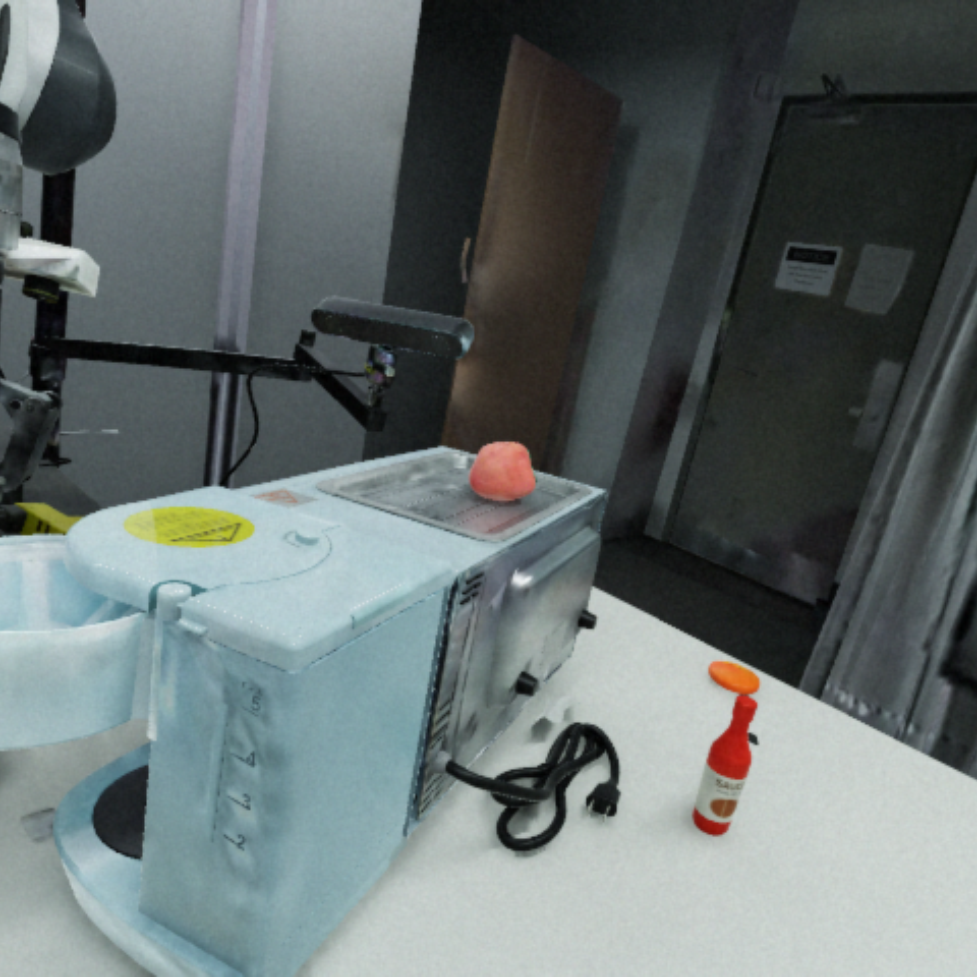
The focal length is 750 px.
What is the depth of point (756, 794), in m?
0.635
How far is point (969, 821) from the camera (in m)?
0.663
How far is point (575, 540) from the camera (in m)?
0.633
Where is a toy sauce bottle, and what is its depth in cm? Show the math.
Pixel: (717, 798)
Edge pixels: (707, 834), (748, 696)
Span in the image = √((748 - 707)² + (834 - 696)²) = 144 px
Actual span ≈ 11.2 cm
Depth = focal length · actual span / span in the image = 750 · 11.2 / 144 = 58.3 cm
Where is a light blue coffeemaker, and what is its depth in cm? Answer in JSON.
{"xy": [192, 868], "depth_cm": 34.3}
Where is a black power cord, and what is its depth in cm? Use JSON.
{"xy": [554, 776], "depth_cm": 55.8}
